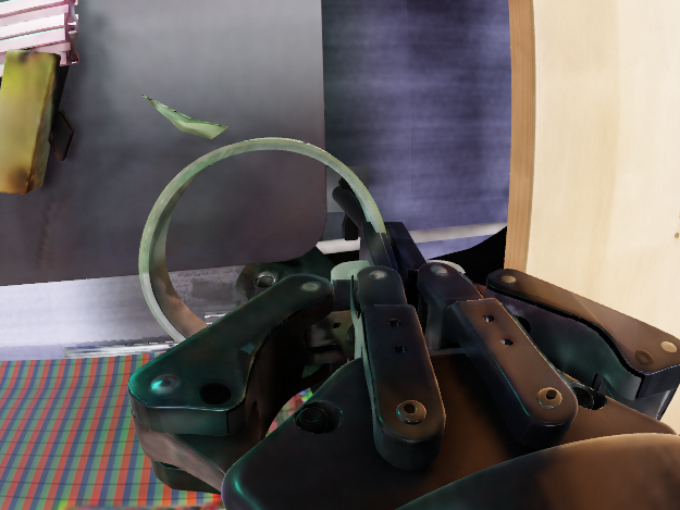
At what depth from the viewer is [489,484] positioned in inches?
1.71

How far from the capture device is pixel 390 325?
10.1 cm

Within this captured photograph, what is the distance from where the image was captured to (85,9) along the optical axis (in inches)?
8.16

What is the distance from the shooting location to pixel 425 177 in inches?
46.33

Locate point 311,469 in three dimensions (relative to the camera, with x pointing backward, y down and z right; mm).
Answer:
(-75, 35, -4)

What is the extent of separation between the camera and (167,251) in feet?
0.851

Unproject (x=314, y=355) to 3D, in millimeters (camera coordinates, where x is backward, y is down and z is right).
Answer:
(-126, 26, -6)

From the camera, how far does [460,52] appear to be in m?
1.092

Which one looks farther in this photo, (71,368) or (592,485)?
(71,368)

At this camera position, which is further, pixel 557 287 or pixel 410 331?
pixel 557 287

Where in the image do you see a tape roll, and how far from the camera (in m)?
(170, 310), 0.162 m

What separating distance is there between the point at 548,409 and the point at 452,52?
3.780 ft

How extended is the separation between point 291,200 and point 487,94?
3.364 feet

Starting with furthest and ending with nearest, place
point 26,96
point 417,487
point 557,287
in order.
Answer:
point 26,96 → point 557,287 → point 417,487

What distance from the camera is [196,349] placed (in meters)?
0.096

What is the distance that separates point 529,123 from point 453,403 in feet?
0.734

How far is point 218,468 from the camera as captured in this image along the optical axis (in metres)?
0.078

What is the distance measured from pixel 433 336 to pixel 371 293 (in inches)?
0.76
